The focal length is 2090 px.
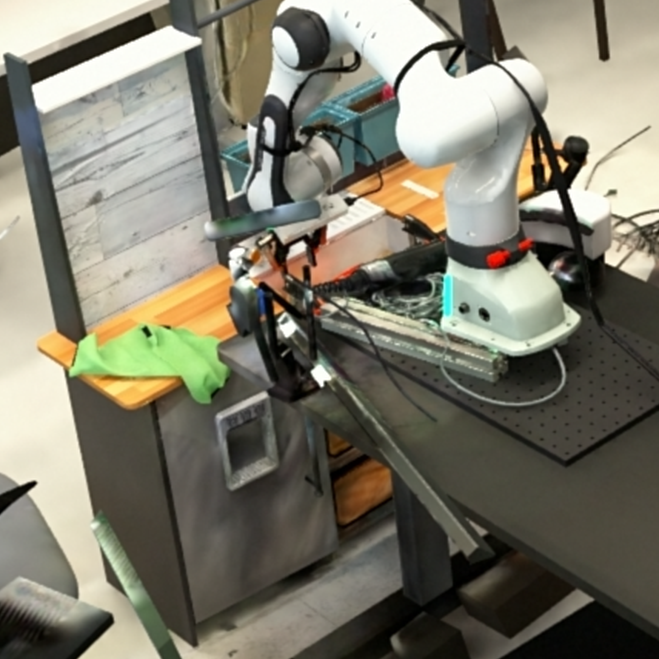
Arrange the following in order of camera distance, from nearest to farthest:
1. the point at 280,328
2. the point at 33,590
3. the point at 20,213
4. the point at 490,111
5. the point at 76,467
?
the point at 33,590 → the point at 490,111 → the point at 280,328 → the point at 76,467 → the point at 20,213

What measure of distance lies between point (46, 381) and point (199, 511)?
1.066 m

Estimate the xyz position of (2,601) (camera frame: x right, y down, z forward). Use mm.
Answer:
(-430, 357, 2741)

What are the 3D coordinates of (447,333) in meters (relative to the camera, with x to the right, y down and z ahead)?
(0.182, 0.006, 3.236)

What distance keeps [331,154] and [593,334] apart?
597 millimetres

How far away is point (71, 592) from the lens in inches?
126.18

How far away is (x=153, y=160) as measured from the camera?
368.2 cm

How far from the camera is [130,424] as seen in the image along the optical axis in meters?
3.644

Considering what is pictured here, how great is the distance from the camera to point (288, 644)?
150.70 inches

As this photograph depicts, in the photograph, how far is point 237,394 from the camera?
3660 millimetres

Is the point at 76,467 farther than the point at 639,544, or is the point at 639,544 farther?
the point at 76,467

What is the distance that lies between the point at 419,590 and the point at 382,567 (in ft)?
0.847

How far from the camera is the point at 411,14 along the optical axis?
10.191 ft

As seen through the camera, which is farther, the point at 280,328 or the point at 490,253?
the point at 280,328

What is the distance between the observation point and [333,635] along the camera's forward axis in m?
3.713

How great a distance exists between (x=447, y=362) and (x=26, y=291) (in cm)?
203.4

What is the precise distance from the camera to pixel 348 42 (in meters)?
3.193

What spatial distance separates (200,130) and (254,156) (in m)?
0.247

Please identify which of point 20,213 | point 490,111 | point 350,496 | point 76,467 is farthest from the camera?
point 20,213

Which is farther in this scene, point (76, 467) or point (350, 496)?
point (76, 467)

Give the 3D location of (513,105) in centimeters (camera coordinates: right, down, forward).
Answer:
(26.8, -32.7, 304.6)

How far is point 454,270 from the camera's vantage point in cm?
317.0

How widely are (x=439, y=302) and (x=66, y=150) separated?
2.316 feet
